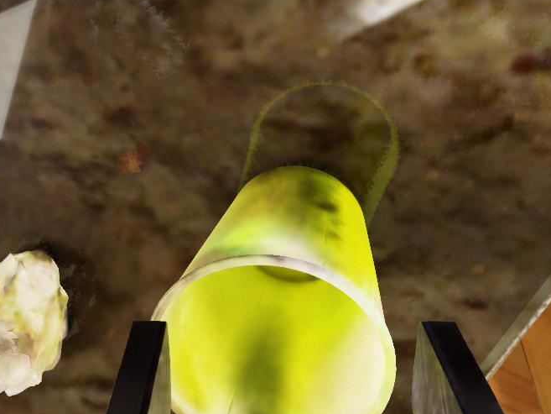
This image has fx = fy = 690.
Relative to the jaws, the side-to-side position of the crumpled paper towel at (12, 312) is 11.4 centimeters left.
With the gripper as reference, the point at (232, 403) sits to the left.
The separation between the fingertips and the yellow green cup measures 13.7 centimeters.
Depth-wise, along the approach, the crumpled paper towel lies in front of the fingers by 14.6 centimeters.
To be aimed dead at the point at (232, 403), I should move in my camera view down.
